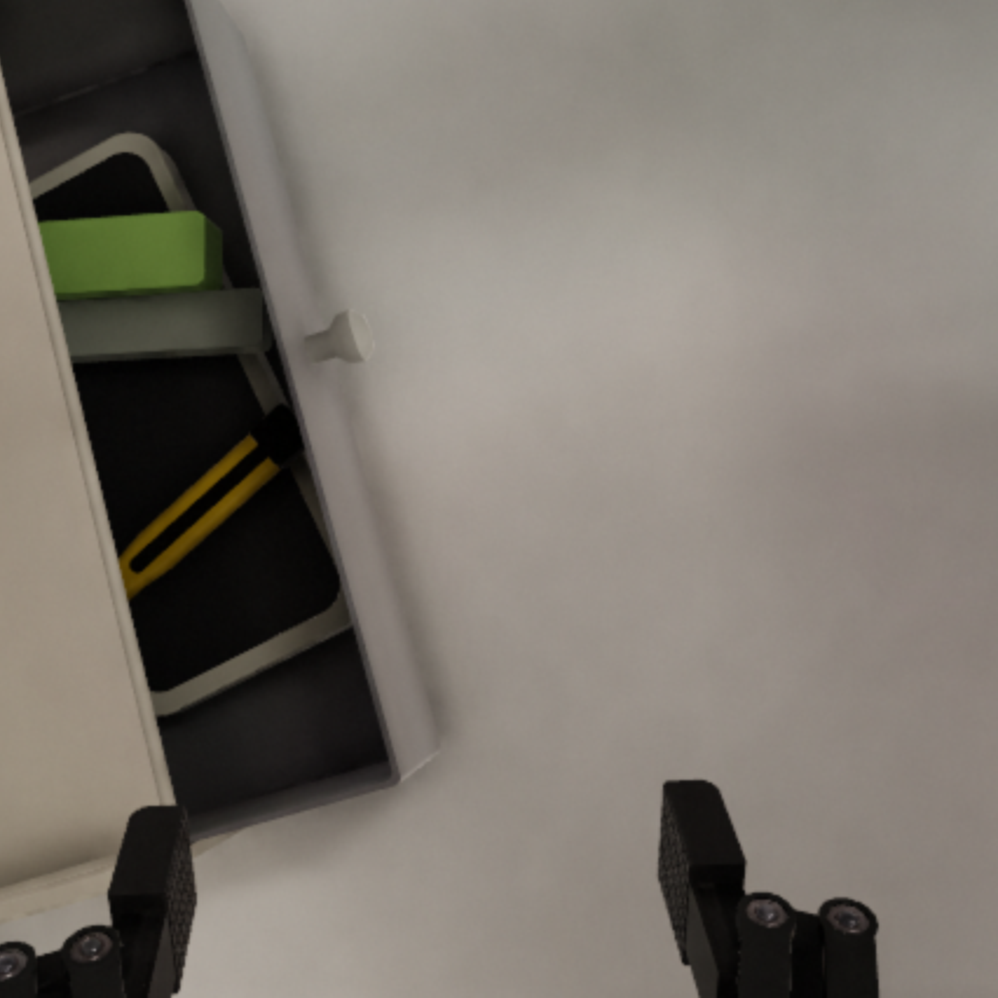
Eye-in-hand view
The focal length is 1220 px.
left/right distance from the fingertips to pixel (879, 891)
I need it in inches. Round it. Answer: right by 5
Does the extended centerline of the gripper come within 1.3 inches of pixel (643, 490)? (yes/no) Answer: No
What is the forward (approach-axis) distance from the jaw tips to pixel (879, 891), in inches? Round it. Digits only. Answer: 4
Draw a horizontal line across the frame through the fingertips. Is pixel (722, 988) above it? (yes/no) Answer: No
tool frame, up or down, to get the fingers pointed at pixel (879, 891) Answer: down
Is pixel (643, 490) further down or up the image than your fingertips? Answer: Up
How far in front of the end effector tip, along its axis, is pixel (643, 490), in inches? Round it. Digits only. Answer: 7
